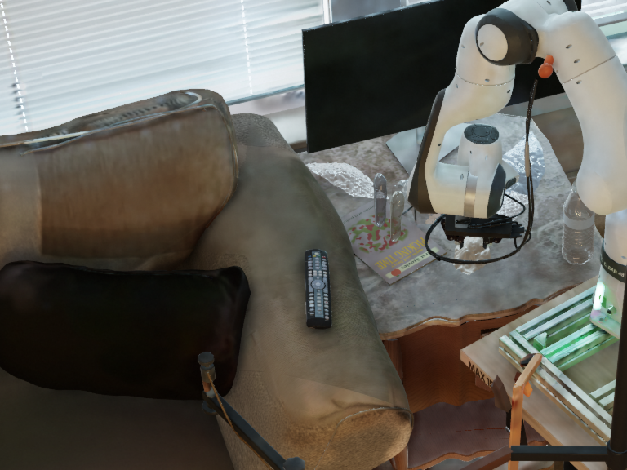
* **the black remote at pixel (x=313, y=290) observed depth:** 402 cm.
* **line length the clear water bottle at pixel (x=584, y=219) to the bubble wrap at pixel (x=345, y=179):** 57 cm.
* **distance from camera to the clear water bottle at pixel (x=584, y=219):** 419 cm.
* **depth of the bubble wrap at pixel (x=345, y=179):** 449 cm.
